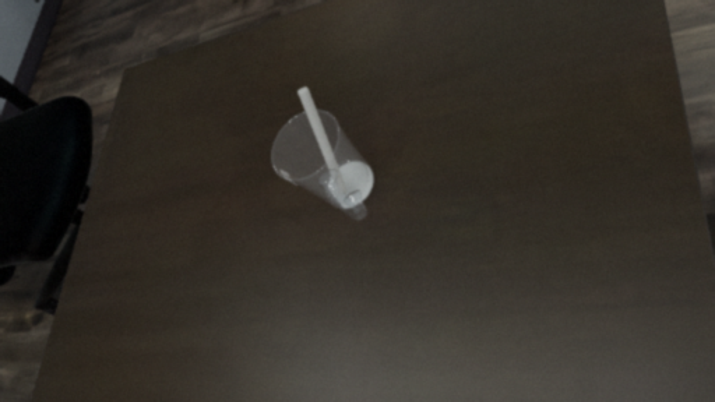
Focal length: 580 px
Question: Work out how far the point at (691, 43) is from the camera's viewpoint. Answer in centimetres. Roughly is fine. Number only.
Answer: 137

Question: Work out how far the point at (208, 215) is from the camera's viewpoint. Answer in centimetres. Roughly is fine. Number only.
Answer: 77

Question: Work out how far the clear cup at (347, 173) is from the camera's viewpoint. Answer in centimetres. Roughly is fine. Number only.
Answer: 61

